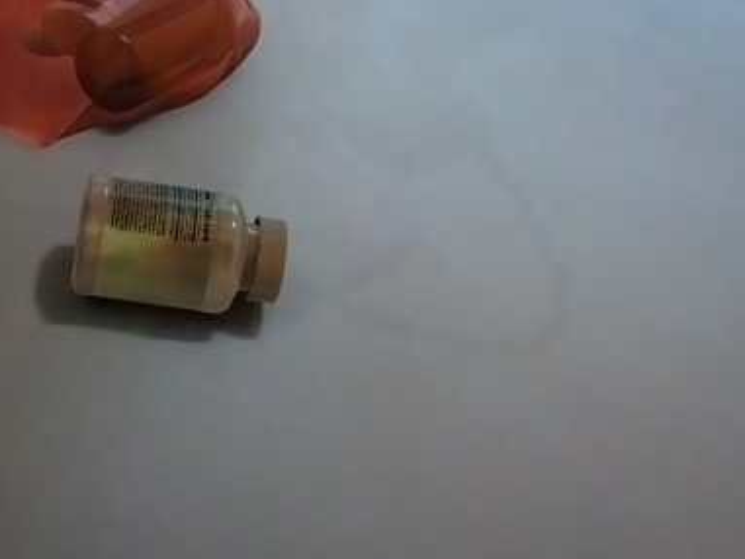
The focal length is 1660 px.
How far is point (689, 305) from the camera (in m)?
0.847
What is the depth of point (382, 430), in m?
0.731
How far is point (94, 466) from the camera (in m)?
0.684
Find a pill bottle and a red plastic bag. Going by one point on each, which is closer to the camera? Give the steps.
Pill bottle: pixel (133, 253), depth ~ 73.9 cm
Red plastic bag: pixel (63, 32), depth ~ 84.8 cm
Compare the depths: 73.9 < 84.8
Answer: pill bottle
